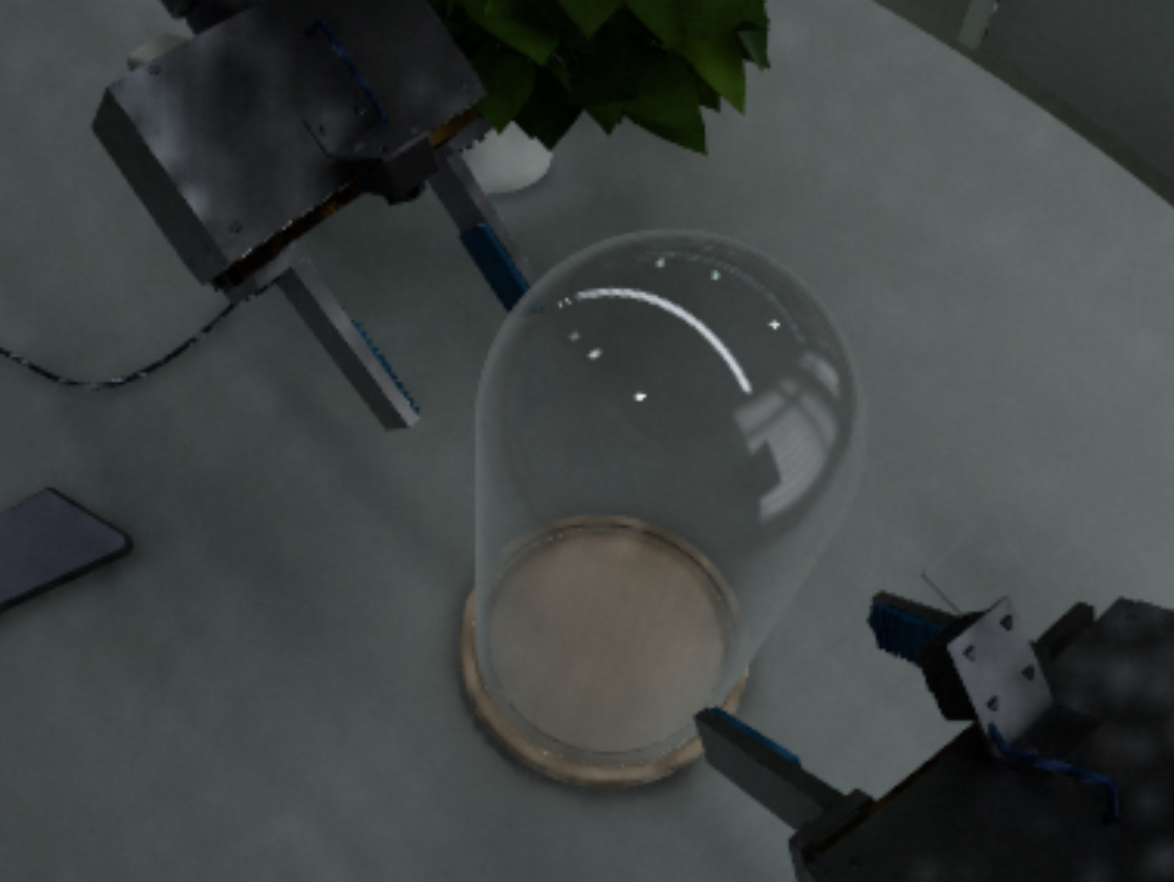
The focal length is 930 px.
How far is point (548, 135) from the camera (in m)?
0.527
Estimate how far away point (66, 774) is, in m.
0.466
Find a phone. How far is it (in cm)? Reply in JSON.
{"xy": [7, 566], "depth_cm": 52.8}
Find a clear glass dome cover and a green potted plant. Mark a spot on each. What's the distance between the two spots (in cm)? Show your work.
Clear glass dome cover: at (678, 545), depth ≈ 28.2 cm
Green potted plant: at (563, 10), depth ≈ 46.5 cm
Difference in the image plane ≈ 27.4 cm
Depth difference = 46.5 - 28.2 = 18.3 cm
Straight-line distance = √(difference in the image plane² + depth difference²) = √(27.4² + 18.3²) = 32.9 cm
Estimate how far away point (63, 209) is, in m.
0.730
